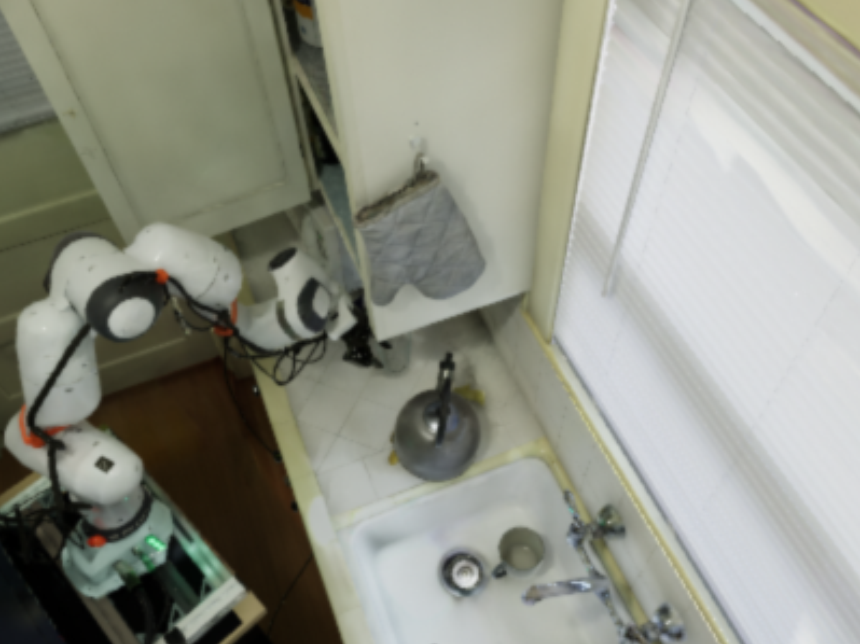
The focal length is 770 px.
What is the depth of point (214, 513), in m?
2.63
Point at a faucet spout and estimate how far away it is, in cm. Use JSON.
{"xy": [600, 582], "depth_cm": 138.2}
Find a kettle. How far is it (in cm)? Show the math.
Location: (414, 453)
Opposite edges: (399, 461), (476, 409)
Apparent size = √((476 − 399)² + (461 − 409)²) = 93 px
True size ≈ 20.0 cm
Distance = focal length × true size / apparent size = 770 × 20.0 / 93 = 165.6 cm
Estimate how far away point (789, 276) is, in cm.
80.7
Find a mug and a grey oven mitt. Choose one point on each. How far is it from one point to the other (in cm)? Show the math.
Mug: at (524, 556), depth ≈ 175.7 cm
Grey oven mitt: at (417, 229), depth ≈ 118.8 cm
Gap in the image plane ≈ 69.2 cm
Depth gap = 175.7 − 118.8 = 56.9 cm
Distance = √(gap in the image plane² + depth gap²) = √(69.2² + 56.9²) = 89.6 cm
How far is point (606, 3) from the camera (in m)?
0.95
